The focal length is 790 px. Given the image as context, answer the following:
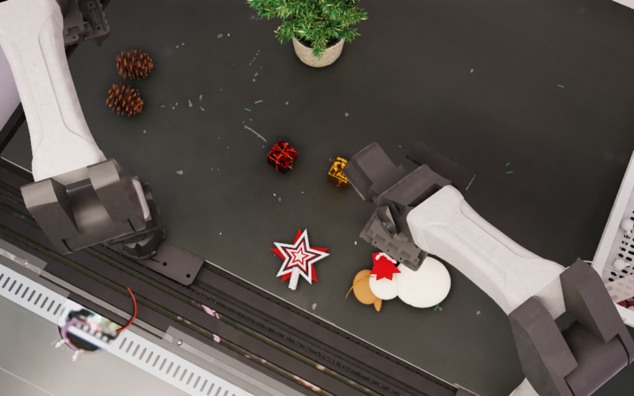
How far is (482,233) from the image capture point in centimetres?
80.3

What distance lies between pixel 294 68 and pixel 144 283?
1.364 ft

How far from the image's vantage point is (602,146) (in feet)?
4.057

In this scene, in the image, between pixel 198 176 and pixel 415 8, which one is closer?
pixel 198 176

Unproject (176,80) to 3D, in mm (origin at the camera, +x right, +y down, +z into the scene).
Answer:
(-226, -190, 1267)

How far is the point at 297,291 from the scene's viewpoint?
3.796 ft

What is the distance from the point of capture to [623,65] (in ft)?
4.211

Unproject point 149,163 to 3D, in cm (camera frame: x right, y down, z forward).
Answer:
(-25.9, -5.4, 122.0)

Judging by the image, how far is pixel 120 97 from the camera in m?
1.205

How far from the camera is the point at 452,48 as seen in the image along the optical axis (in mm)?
1290

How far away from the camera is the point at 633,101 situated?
126.2 centimetres

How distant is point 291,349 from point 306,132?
33.9 cm

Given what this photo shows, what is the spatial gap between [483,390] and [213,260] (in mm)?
433

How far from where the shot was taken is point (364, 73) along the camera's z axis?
127.4 centimetres

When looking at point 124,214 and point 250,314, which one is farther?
point 250,314

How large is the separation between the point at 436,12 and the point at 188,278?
0.598 meters

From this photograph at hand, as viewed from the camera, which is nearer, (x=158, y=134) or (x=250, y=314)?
(x=250, y=314)
